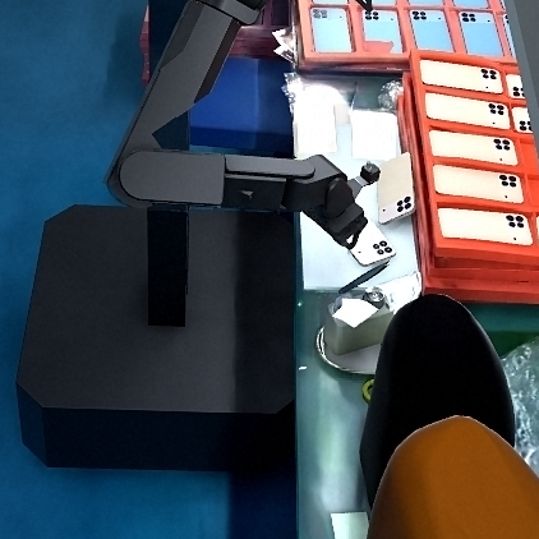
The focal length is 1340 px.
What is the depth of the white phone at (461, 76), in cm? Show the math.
Physical span ≈ 16.5 cm
Edges: (421, 71), (501, 82)
Apparent span = √((501 − 421)² + (82 − 71)²) = 81 px
Depth = focal length × physical span / apparent span = 1340 × 16.5 / 81 = 273.0 cm
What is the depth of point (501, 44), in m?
2.931
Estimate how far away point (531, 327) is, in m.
2.389
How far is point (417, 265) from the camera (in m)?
2.468
